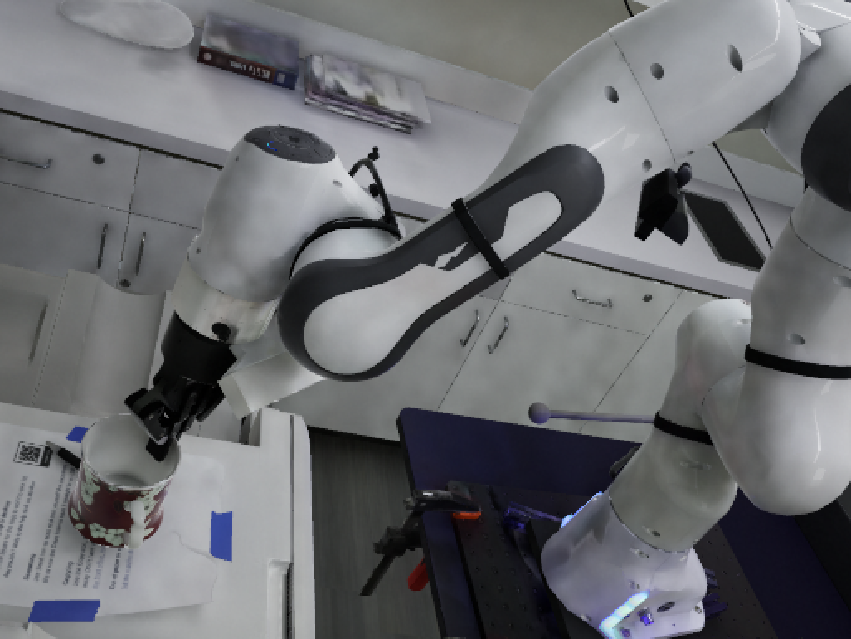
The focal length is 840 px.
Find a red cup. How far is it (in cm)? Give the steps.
Pixel: (118, 508)
Endpoints: (79, 468), (165, 496)
Size in pixels = √((165 − 79)² + (496 − 468)²) = 90 px
Real size ≈ 8.3 cm
Depth = focal length × real size ÷ size in pixels = 840 × 8.3 ÷ 90 = 77.5 cm
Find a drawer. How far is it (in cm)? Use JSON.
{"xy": [594, 296], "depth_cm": 211.1}
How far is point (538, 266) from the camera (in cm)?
203.0
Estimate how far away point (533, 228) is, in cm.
58.4
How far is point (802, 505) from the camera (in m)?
0.760
